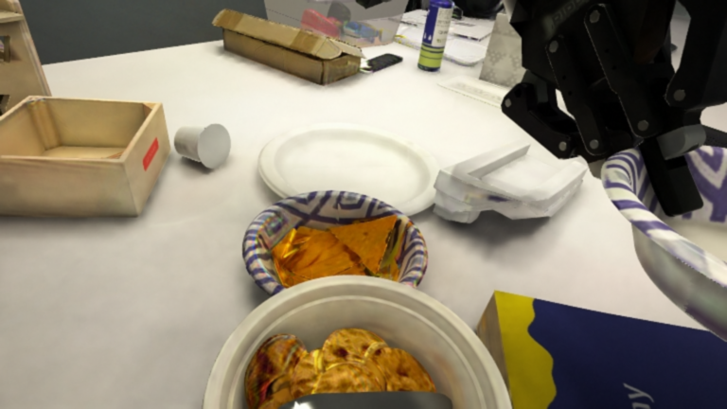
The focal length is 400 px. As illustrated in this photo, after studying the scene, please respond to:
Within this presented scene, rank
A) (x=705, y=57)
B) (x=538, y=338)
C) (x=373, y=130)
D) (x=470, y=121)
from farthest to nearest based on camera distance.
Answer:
(x=470, y=121) > (x=373, y=130) > (x=538, y=338) > (x=705, y=57)

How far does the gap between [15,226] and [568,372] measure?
17.81 inches

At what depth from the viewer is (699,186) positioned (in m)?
0.204

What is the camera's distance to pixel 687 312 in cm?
14.7

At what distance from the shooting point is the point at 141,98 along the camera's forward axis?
59.0 cm

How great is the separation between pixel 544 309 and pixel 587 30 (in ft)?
0.597

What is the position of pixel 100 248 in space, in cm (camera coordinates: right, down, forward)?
(-22.5, 3.8, 34.1)

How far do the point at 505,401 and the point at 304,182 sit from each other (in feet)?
1.036

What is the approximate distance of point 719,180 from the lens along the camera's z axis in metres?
0.202

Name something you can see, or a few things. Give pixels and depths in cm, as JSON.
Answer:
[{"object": "corn chip", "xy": [376, 232], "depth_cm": 35.3}, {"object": "white plastic tray", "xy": [458, 199], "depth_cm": 40.1}, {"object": "wooden open box", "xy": [105, 182], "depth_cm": 35.1}, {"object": "long cardboard box", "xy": [331, 64], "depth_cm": 71.8}, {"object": "small white cup", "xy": [192, 139], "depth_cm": 43.7}, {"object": "golden-brown snack", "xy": [345, 344], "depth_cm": 25.6}]

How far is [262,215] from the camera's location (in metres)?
0.343

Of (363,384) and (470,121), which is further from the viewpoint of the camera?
(470,121)

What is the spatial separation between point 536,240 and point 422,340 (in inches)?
8.89

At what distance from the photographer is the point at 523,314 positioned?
276mm

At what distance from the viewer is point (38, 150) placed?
1.410 feet

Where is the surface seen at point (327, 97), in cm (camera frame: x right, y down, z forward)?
(-6.3, -18.5, 68.4)

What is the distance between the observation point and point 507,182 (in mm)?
462

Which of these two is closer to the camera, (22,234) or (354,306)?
(354,306)
